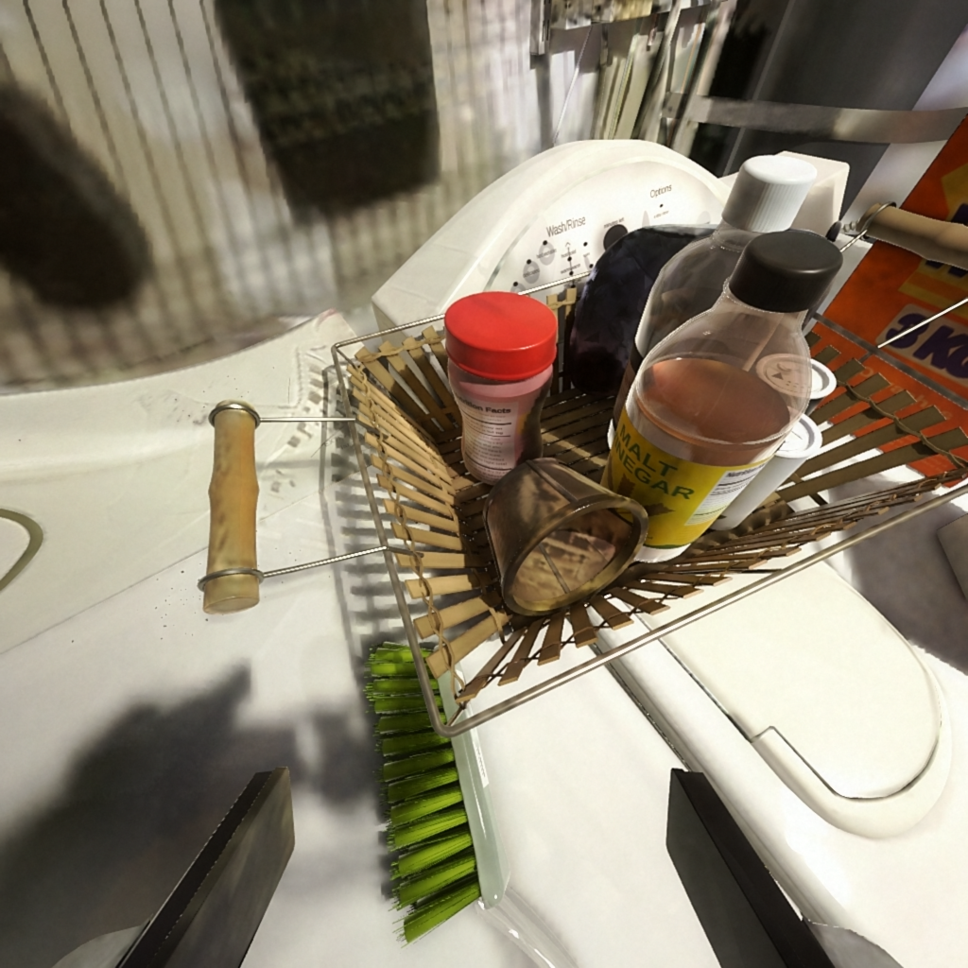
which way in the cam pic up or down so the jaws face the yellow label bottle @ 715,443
Looks like up.
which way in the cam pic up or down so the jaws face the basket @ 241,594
Looks like up.
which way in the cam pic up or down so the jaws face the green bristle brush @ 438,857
Looks like down.
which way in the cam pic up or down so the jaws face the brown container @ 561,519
Looks like up.
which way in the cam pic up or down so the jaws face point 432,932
Looks like down.
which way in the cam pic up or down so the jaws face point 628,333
Looks like up.
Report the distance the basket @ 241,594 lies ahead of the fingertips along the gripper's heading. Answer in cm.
I'd say 5.0 cm.
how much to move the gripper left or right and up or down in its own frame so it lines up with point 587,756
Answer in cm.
It's 6.2 cm right and 10.4 cm down.
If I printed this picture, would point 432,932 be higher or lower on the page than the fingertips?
Point 432,932 is lower in the picture.
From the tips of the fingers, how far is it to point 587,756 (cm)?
The gap is 16.5 cm.
